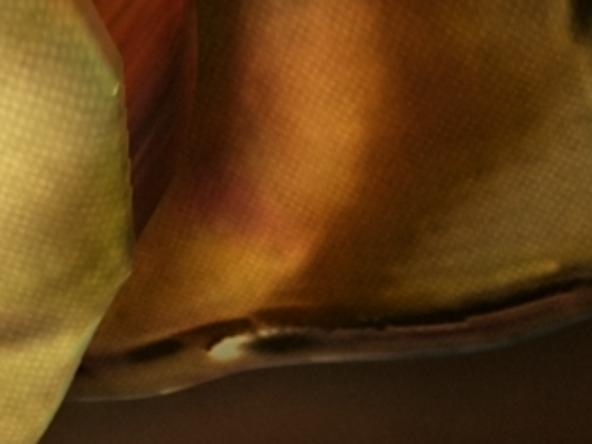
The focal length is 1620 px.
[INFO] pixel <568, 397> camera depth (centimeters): 17.3
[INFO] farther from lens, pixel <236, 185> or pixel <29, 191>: pixel <236, 185>
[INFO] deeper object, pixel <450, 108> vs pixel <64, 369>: pixel <450, 108>
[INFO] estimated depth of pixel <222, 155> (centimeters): 16.6
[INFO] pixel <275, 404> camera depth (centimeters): 18.5
